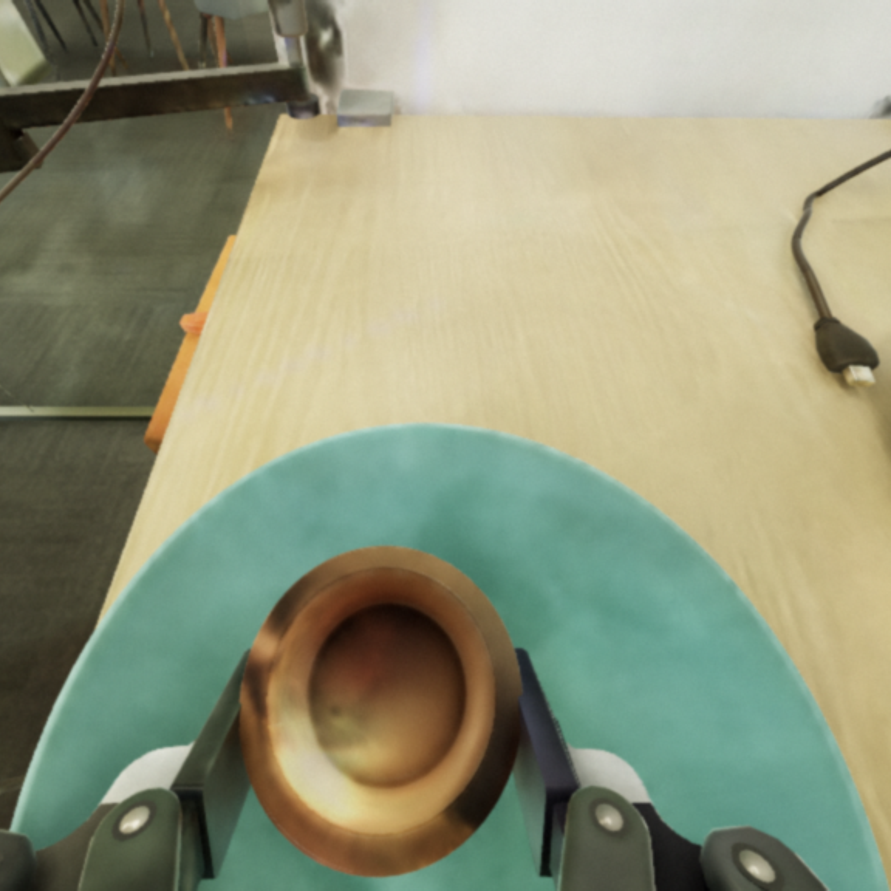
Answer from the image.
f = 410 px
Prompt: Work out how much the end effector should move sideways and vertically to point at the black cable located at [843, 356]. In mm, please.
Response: right: 243 / up: 85

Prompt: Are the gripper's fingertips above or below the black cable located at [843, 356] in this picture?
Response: below

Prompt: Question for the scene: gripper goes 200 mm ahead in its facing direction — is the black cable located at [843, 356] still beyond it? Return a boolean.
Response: false

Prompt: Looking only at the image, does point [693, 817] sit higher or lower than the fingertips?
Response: lower

